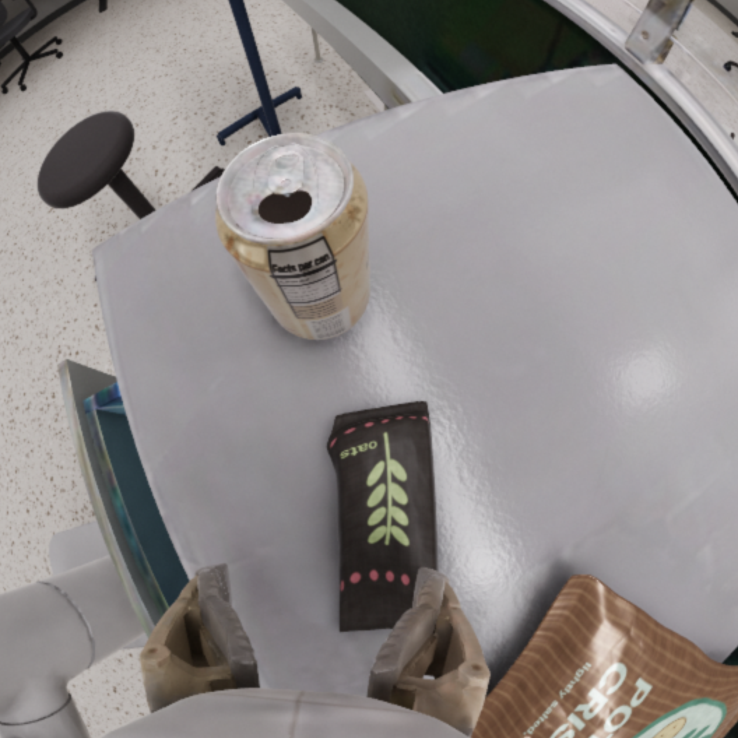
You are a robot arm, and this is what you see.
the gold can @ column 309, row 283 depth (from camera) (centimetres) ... 15.7
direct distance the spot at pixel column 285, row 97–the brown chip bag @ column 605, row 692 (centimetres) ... 172.8
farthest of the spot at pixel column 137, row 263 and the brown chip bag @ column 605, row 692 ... spot at pixel column 137, row 263
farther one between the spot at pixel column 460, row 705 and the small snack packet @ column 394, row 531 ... small snack packet @ column 394, row 531
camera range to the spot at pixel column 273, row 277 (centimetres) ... 15.0
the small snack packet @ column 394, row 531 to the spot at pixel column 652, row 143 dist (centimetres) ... 43.7
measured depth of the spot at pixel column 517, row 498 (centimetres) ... 23.0
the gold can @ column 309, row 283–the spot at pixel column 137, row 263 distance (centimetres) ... 19.5
